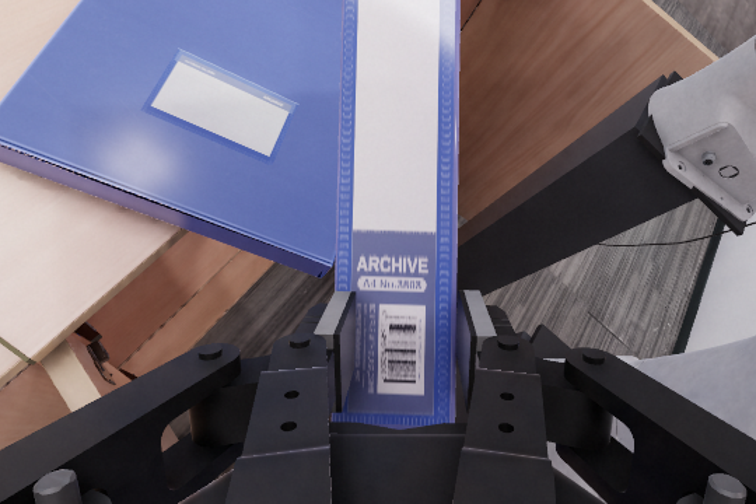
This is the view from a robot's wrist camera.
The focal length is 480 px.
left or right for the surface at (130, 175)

Left.

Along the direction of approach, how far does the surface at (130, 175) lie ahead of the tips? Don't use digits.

Twenty centimetres.

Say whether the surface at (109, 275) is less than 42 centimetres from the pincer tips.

Yes.

